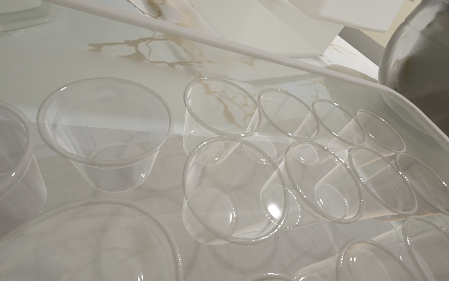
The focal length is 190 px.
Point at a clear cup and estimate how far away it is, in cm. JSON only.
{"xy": [234, 192], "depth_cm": 10.9}
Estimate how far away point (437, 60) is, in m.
0.231
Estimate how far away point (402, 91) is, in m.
0.276
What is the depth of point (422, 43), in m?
0.245
